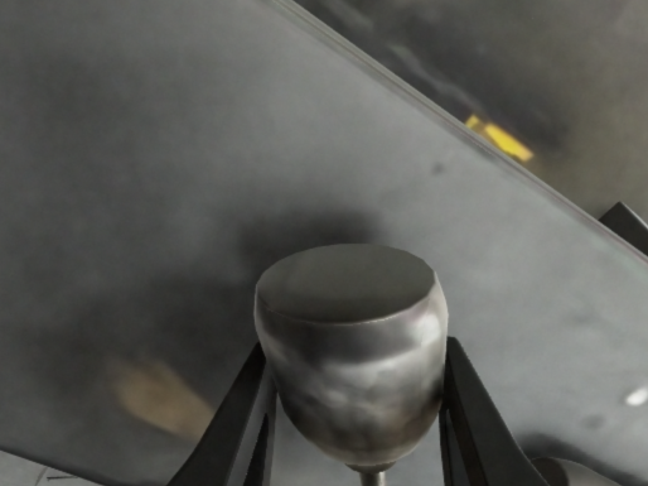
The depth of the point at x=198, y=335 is 15.8 centimetres.
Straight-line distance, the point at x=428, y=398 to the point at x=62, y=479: 65.8 centimetres.
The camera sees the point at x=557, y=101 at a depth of 62.1 centimetres.
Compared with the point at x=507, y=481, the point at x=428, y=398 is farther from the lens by 2.4 centimetres.
